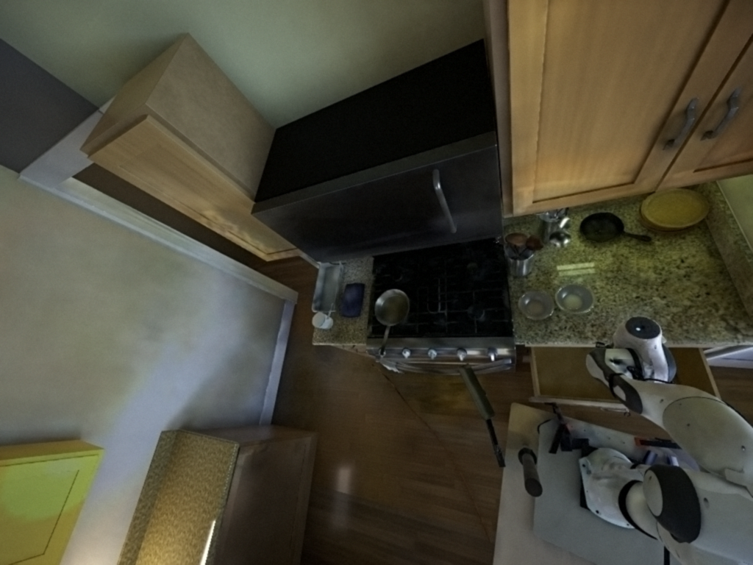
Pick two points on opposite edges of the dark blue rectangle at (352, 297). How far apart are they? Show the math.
Physical span ~ 21.8 cm
Opposite edges: (350, 317), (354, 283)
Apparent span = sqrt((354 - 350)**2 + (317 - 283)**2) = 34 px
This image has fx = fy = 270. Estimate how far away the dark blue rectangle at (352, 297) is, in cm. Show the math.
Depth = focal length * physical span / apparent span = 270 * 21.8 / 34 = 173.1 cm
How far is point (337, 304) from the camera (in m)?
1.742
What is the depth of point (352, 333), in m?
1.617
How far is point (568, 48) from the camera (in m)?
0.486
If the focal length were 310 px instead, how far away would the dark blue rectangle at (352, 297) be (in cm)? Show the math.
Depth = focal length * physical span / apparent span = 310 * 21.8 / 34 = 198.8 cm
